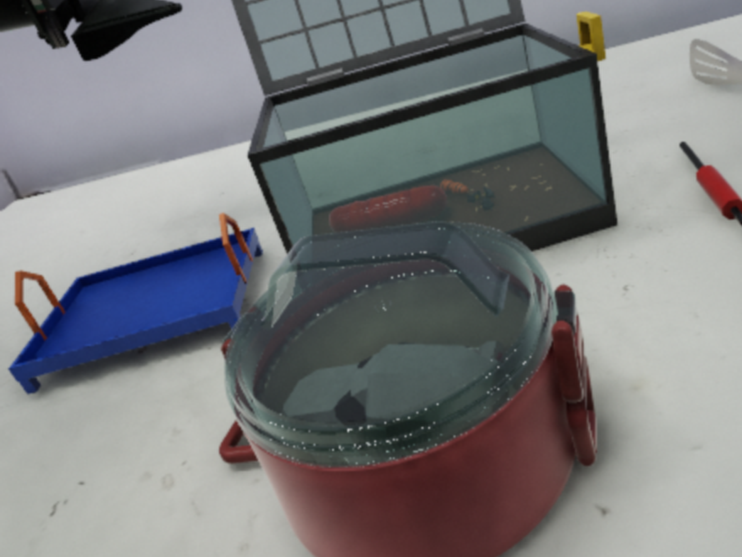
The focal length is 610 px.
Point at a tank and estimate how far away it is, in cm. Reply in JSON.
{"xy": [456, 103], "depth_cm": 38.0}
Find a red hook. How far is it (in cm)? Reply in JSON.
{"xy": [725, 196], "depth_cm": 40.9}
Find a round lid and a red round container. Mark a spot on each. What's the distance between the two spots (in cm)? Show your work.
Round lid: pixel (365, 358), depth ≈ 23.7 cm
Red round container: pixel (478, 515), depth ≈ 22.8 cm
Offset across the image ≈ 7.1 cm
Depth offset = 23.7 - 22.8 = 0.9 cm
Total distance = sqrt(offset across the image^2 + depth offset^2) = sqrt(7.1^2 + 0.9^2) = 7.2 cm
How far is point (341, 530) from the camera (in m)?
0.23
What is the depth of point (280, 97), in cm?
49.7
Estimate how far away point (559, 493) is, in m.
0.26
